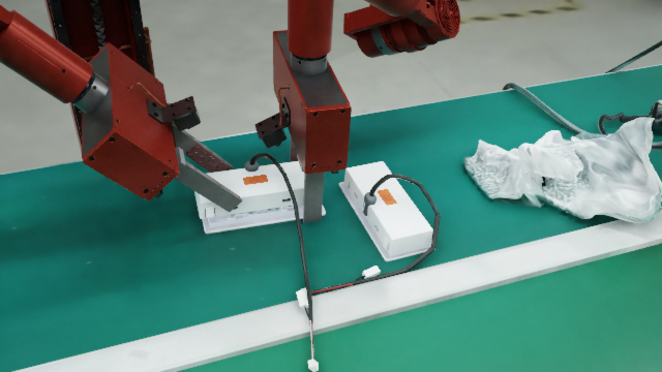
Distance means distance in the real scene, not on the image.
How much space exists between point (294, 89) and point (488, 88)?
201.5cm

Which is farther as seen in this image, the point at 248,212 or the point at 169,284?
the point at 248,212

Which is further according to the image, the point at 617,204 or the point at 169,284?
the point at 617,204

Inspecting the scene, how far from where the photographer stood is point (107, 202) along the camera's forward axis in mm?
756

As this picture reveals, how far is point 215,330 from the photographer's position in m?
0.62

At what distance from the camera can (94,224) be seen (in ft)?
2.38

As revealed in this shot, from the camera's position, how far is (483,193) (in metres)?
0.80

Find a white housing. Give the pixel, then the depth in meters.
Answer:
(382,212), 0.722 meters

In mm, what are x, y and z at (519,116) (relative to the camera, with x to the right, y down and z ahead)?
(271, -100, 941)

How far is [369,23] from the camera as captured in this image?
2.635ft

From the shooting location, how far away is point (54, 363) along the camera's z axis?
22.89 inches

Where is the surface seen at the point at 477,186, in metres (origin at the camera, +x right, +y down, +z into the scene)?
(0.181, 0.001, 0.811)

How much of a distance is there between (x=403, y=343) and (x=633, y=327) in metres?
0.24

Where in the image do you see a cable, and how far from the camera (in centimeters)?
(302, 297), 63.8 centimeters

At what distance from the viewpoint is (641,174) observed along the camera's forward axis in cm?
77.3

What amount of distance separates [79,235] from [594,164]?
1.934ft

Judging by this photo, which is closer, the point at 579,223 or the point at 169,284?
the point at 169,284

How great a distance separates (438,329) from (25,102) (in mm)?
2071

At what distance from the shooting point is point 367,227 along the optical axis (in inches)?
29.14
